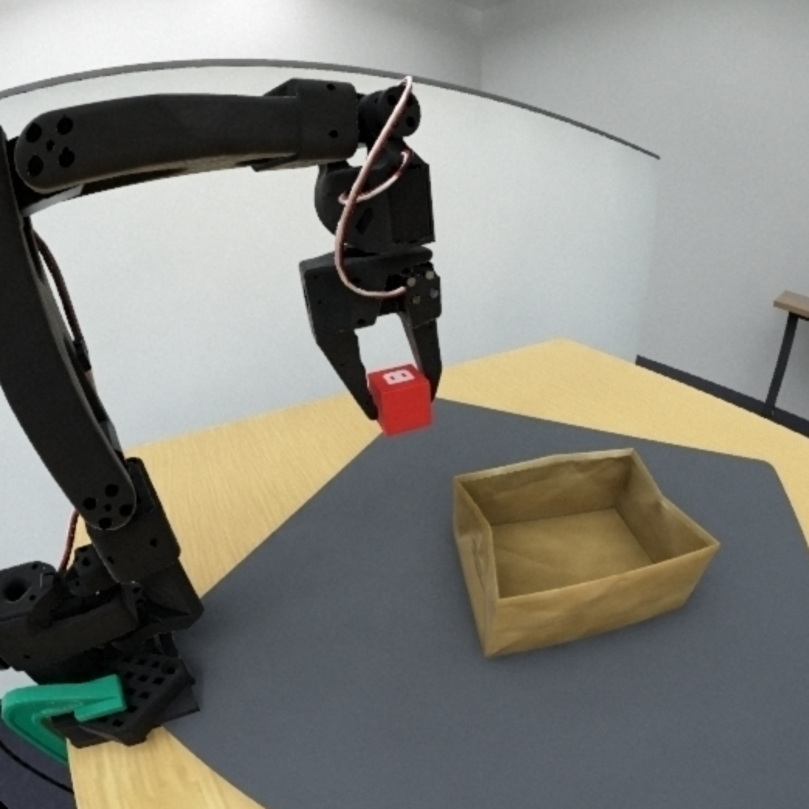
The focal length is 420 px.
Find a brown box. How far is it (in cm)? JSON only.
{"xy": [529, 557], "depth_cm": 24.4}
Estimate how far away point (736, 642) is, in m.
0.159
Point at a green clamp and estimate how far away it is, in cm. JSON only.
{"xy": [86, 699], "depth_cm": 10.0}
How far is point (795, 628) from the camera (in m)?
0.152
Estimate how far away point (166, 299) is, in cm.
49.9
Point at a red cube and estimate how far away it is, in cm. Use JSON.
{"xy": [394, 394], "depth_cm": 23.1}
